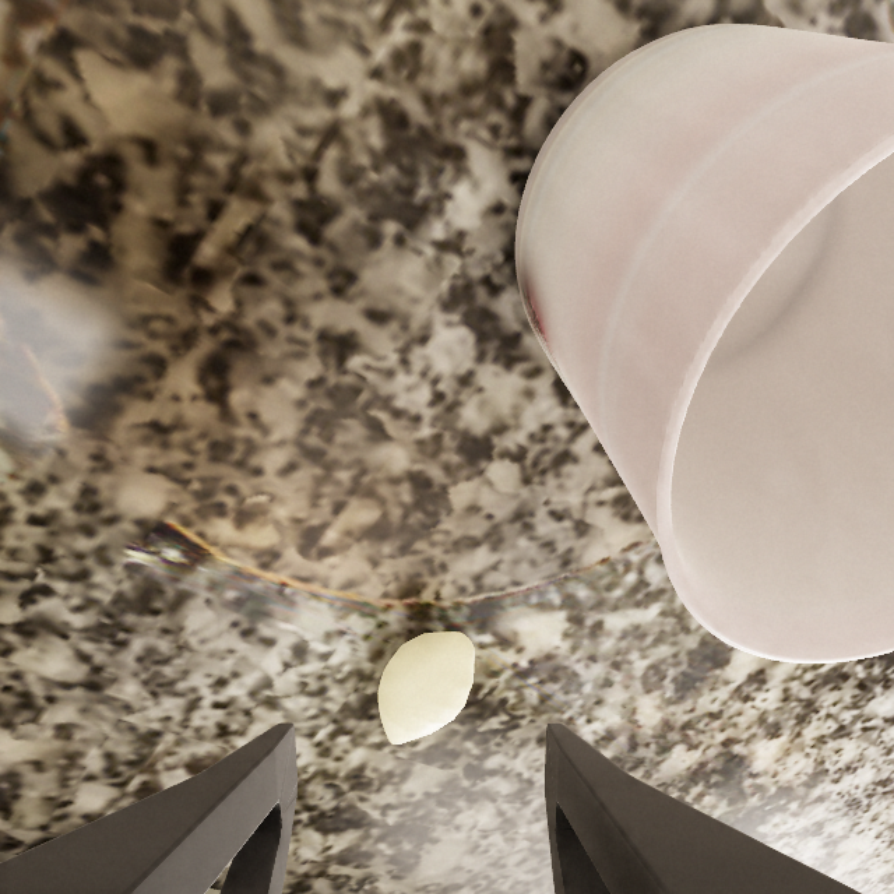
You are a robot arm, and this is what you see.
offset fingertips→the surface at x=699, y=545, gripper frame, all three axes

Right: 5.1 centimetres, then up: 3.4 centimetres, then forward: 1.5 centimetres.

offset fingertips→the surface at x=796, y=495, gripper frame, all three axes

Right: 7.9 centimetres, then up: 3.6 centimetres, then forward: 3.9 centimetres.

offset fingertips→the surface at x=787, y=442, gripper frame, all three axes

Right: 8.2 centimetres, then up: 4.3 centimetres, then forward: 5.3 centimetres.

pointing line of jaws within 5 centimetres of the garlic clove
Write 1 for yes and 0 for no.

1

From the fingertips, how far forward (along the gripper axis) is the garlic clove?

6.8 centimetres.

